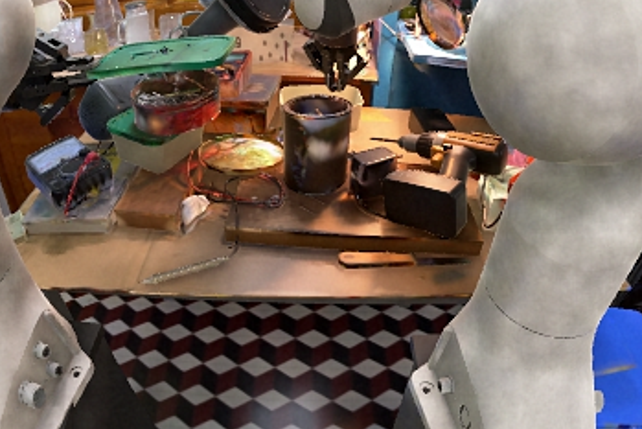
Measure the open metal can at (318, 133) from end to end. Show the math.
True size ≈ 15.3 cm
Endpoints: (318, 93), (318, 195)
Apparent size = 195 - 93 = 102 px
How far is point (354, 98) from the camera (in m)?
0.916
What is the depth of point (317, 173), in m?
0.602
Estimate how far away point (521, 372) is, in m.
0.314
